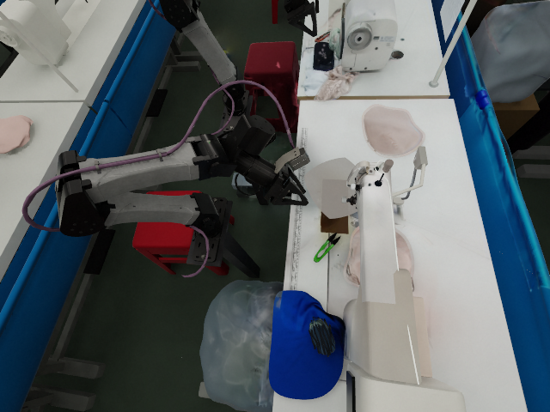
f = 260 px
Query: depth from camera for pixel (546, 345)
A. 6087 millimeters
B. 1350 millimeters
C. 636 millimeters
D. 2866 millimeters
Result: C
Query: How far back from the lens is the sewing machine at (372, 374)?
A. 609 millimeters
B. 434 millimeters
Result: B
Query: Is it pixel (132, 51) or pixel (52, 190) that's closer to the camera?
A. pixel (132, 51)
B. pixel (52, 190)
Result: B
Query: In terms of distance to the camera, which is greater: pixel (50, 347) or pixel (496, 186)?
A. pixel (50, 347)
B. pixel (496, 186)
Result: A
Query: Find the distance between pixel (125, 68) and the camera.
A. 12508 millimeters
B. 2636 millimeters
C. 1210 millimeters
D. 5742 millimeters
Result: C
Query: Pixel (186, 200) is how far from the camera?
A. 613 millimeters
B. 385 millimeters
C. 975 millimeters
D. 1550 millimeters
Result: A
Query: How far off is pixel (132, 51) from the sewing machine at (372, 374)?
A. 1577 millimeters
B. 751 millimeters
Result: A
